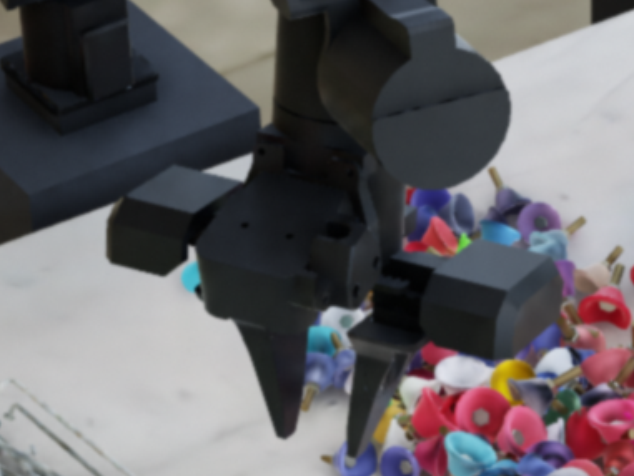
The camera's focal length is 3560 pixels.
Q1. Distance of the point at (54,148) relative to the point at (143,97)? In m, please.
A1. 0.06 m.

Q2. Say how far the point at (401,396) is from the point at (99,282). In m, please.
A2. 0.19 m.

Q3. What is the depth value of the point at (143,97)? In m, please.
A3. 1.90 m.

